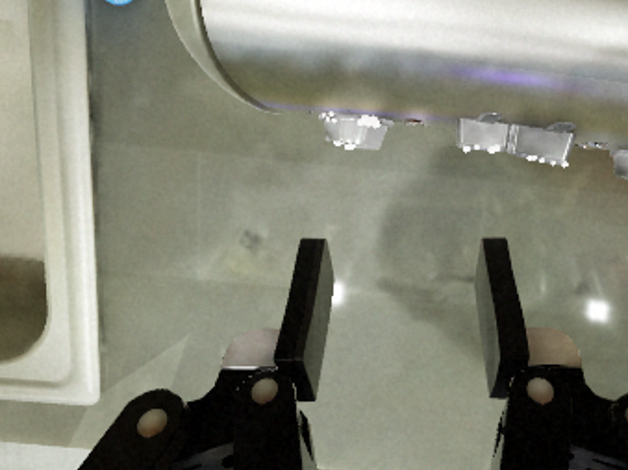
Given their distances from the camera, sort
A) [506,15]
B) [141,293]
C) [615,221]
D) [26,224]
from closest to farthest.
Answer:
[506,15] → [615,221] → [141,293] → [26,224]

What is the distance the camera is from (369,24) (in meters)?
0.155

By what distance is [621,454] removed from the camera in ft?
0.264

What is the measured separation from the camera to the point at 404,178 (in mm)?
363

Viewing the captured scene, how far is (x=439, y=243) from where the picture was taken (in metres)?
0.370

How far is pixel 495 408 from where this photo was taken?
0.397 m

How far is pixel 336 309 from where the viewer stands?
404mm

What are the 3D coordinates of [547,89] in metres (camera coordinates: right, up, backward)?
(0.088, 0.055, -0.159)

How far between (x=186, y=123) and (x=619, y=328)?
39.4 centimetres

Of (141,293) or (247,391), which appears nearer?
(247,391)

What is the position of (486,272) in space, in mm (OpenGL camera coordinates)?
(44, -10, -112)

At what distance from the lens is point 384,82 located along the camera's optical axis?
0.178 meters

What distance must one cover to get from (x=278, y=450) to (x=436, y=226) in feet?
0.982

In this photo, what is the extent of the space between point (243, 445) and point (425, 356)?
330 mm

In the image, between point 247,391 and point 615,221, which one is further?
point 615,221

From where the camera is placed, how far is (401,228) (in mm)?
374

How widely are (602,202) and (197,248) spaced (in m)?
0.334

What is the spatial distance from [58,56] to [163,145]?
9.4 cm

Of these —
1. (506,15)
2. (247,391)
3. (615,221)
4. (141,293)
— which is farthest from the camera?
(141,293)

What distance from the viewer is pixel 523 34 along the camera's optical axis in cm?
14.3

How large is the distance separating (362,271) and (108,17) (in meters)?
0.271

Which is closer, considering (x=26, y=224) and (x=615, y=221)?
(x=615, y=221)

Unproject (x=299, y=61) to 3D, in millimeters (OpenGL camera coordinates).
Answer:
(-4, 65, -176)
